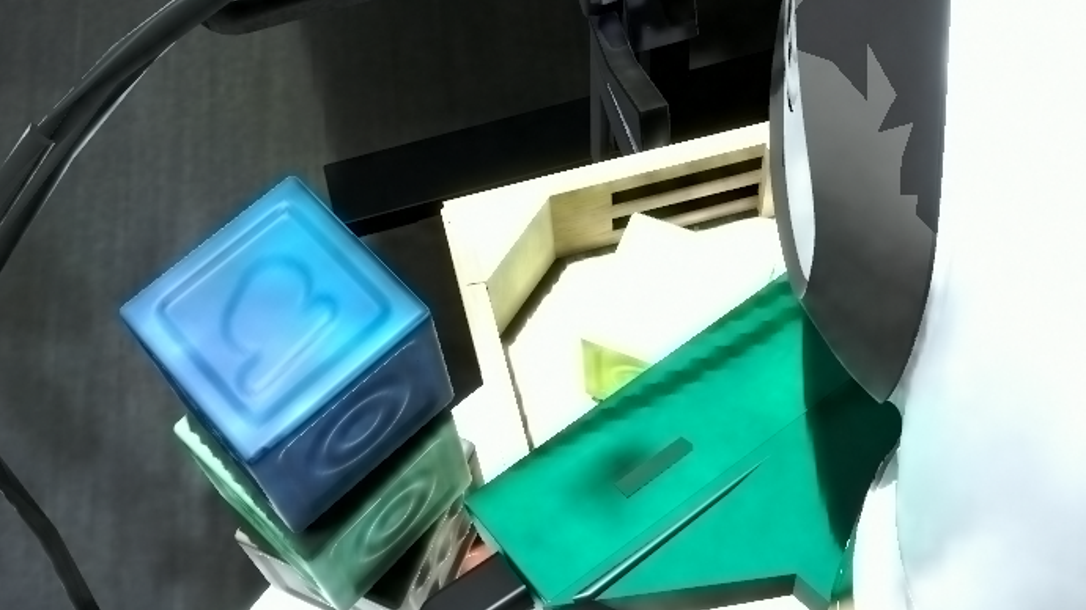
1. Tell me how far it is between the blue block at pixel 282,395 and the green block at pixel 354,543. I need it in cm. Just the number.
7.1
2. Say which is nearer to the lens: the green block at pixel 354,543 or the blue block at pixel 282,395.
blue block
3. the blue block at pixel 282,395 how wide
I need it in cm. Just the number.
6.0
